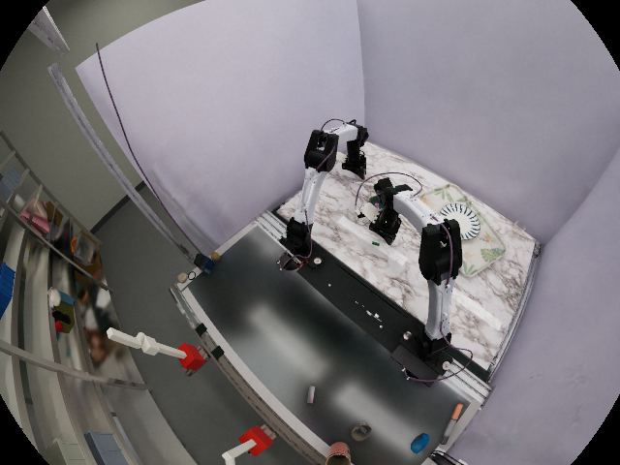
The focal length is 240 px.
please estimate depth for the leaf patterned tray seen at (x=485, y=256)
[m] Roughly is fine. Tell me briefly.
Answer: Looks like 0.82 metres.
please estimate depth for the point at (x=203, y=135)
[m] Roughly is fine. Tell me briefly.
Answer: Looks like 0.73 metres.
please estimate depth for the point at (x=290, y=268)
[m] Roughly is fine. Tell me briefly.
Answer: Looks like 0.94 metres.
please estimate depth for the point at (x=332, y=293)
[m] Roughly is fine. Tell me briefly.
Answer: Looks like 0.85 metres.
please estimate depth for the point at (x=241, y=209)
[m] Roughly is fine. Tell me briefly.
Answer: Looks like 1.02 metres.
